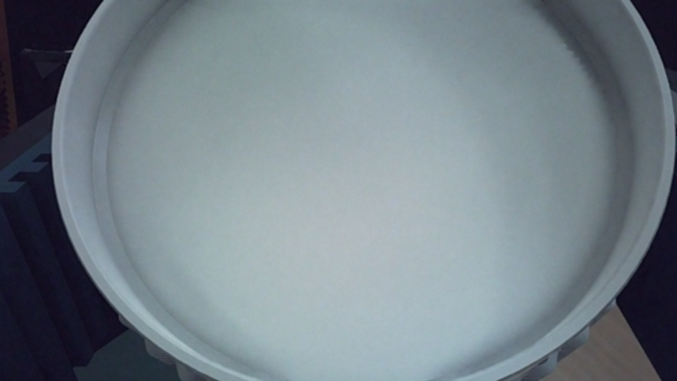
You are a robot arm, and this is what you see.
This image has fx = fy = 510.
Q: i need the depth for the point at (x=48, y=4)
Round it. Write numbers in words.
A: forty inches
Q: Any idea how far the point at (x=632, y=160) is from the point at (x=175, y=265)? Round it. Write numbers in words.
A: two inches
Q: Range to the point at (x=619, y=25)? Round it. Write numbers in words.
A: two inches
